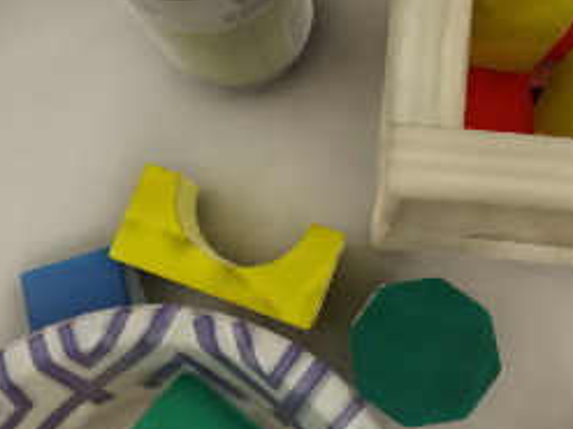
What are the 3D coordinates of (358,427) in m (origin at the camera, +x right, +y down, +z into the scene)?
(0.019, 0.056, 0.200)

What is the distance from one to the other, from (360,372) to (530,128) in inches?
3.14

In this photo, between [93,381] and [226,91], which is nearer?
[93,381]

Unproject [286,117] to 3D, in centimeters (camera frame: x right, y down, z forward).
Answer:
(0.1, -3.2, 24.9)

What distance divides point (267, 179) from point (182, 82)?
4.3 cm

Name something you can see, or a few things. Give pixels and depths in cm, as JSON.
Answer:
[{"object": "green block", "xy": [407, 353], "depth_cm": 19.7}, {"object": "yellow arch block", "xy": [293, 281], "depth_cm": 21.4}]

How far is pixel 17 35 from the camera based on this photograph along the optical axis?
0.260 meters

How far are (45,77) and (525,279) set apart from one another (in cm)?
17.0

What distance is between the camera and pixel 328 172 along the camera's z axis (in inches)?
9.67

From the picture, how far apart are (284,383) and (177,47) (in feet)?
0.315

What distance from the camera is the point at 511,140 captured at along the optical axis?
10.0 cm

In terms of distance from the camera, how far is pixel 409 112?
0.335ft

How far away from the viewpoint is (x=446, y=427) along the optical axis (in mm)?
234

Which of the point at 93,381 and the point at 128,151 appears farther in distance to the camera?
the point at 128,151

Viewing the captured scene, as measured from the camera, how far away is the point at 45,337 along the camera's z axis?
0.211m

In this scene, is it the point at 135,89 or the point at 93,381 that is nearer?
the point at 93,381

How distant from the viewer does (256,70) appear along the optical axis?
0.232 meters

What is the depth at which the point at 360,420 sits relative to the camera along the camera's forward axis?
0.200 meters
